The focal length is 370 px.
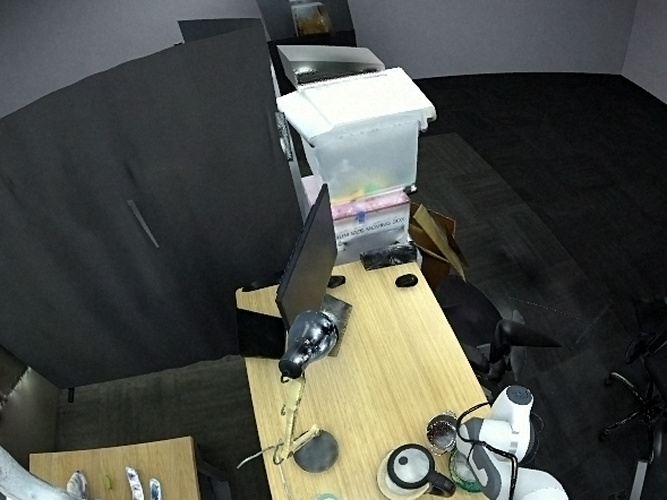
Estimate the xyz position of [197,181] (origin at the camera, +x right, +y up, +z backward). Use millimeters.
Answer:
(-476, 243, -1243)

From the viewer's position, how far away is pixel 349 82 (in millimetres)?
1409

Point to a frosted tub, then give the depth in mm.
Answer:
(355,126), 1289 mm

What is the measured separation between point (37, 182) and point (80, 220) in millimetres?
226

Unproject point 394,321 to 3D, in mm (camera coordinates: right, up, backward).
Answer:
(229, -268, -1371)

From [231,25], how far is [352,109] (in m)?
0.647

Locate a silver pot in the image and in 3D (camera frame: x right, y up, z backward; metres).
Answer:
(438, 444), at (0.335, -0.608, -1.038)

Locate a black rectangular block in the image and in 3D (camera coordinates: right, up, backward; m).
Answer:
(393,253), at (0.252, -0.016, -1.561)

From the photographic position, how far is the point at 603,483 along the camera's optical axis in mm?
1402

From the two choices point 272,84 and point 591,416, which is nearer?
point 272,84

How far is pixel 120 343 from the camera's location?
174.4 cm

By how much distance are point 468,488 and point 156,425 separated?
5.780ft

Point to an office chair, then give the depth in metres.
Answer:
[660,375], 1.316 metres

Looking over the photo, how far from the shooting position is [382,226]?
1635mm

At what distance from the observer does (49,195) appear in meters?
1.067

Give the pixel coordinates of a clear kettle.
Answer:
[416, 472]

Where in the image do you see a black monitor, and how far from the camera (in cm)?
[319, 261], 120.8 cm

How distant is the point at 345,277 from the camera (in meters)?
1.533

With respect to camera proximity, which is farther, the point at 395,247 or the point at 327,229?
the point at 395,247

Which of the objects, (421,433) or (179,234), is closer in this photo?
(421,433)

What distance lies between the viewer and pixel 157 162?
115.0cm

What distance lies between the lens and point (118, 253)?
135.3 cm

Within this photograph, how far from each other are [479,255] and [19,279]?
9.235 feet
